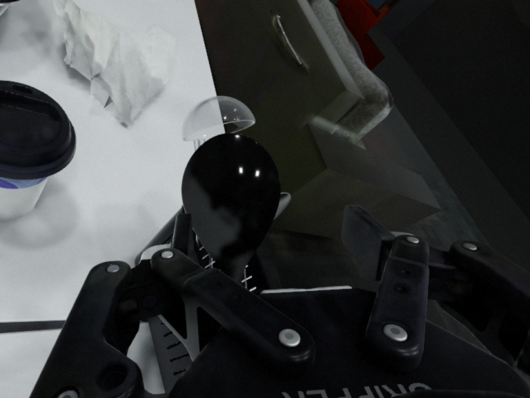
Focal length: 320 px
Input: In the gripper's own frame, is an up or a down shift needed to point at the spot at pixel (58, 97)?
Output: up
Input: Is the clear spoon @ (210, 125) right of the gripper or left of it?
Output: left
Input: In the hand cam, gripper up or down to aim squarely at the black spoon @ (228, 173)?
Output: up
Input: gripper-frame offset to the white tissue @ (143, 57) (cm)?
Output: left 13, up 9, forward 41
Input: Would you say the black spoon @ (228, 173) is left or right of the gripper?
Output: left
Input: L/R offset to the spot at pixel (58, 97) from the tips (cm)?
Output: left 21
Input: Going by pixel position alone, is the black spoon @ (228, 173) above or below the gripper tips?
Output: above
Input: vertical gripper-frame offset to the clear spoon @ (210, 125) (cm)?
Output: up 4
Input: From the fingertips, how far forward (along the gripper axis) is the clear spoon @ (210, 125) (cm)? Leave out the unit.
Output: 5
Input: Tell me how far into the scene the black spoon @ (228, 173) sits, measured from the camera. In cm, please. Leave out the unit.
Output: 17
